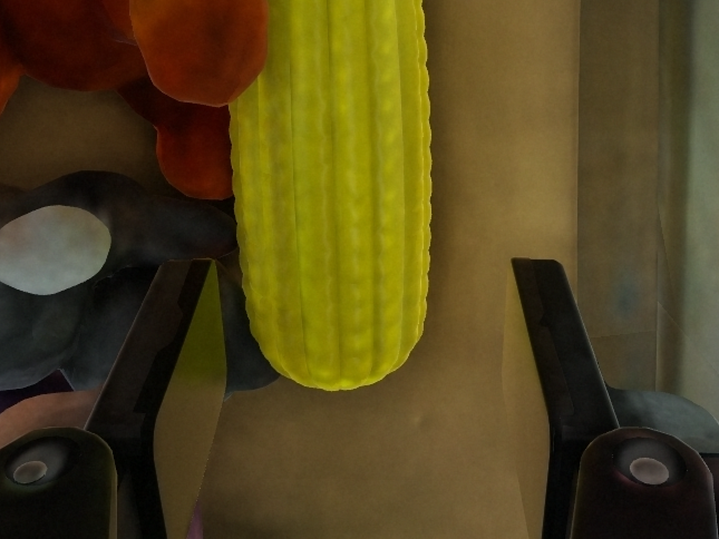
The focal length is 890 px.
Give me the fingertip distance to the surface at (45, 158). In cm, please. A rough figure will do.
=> The surface at (45, 158) is 8cm away.
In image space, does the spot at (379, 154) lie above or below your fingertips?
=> The spot at (379, 154) appears above the fingertips in the photo.
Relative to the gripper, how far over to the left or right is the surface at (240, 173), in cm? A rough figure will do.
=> About 2cm left, I think.
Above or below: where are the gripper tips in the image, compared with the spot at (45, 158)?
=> The gripper tips appear below the spot at (45, 158) in the image.
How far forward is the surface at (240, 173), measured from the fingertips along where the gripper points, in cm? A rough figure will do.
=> 2cm from the fingertips.
